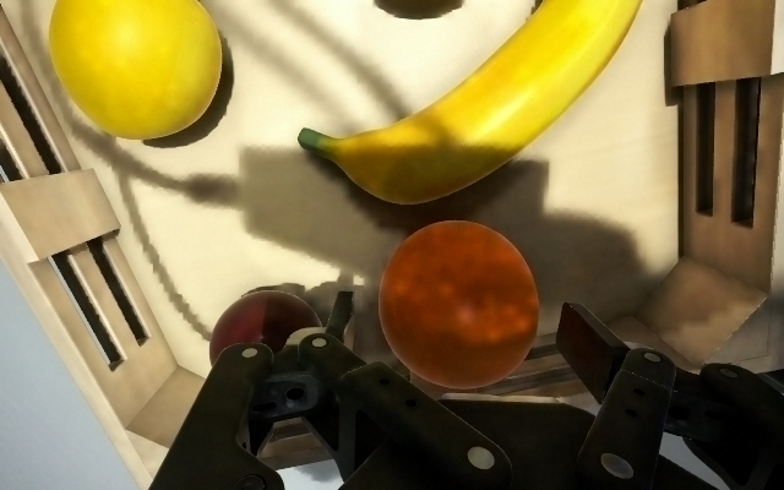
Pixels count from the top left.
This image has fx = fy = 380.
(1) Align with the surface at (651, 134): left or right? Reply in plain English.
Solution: It's right for the surface at (651, 134).
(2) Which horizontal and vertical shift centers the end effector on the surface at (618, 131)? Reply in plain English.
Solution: The offset is 3.1 inches right and 2.9 inches up.
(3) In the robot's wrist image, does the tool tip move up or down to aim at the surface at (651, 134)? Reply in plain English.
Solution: Direction: up.
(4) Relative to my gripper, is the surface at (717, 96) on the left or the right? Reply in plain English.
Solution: Pretty sure it's right.
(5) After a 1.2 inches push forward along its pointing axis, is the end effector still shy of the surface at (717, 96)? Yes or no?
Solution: No.
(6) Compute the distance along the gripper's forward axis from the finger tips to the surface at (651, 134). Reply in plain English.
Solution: 1.3 inches along the approach axis.
